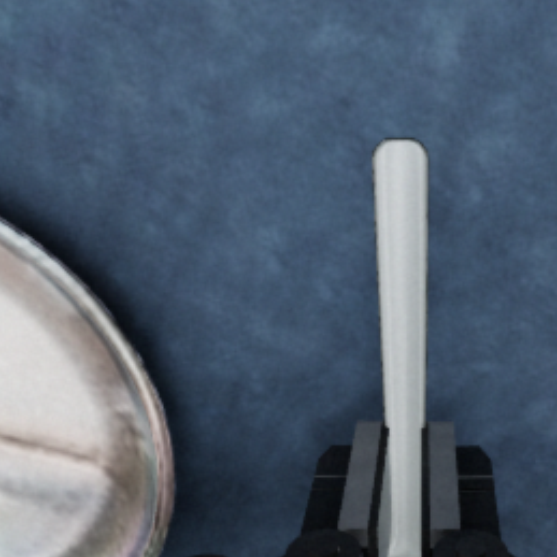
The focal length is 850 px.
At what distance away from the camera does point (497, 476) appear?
210 millimetres

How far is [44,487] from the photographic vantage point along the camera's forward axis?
22.9 cm

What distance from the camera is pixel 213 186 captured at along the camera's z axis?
0.637 feet

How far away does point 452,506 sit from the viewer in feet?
0.46

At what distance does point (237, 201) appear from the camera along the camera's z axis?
0.20 m

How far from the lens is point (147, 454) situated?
0.700 ft

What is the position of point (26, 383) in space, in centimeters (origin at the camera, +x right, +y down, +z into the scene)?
(-5.9, 2.6, 21.9)

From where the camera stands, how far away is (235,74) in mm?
185

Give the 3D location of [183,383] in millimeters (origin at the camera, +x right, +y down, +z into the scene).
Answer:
(-22, 26, 213)

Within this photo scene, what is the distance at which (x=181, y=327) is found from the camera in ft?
0.68

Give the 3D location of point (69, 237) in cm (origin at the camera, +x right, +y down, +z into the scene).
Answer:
(-4.5, -0.8, 20.4)

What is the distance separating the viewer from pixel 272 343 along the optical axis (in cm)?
20.6
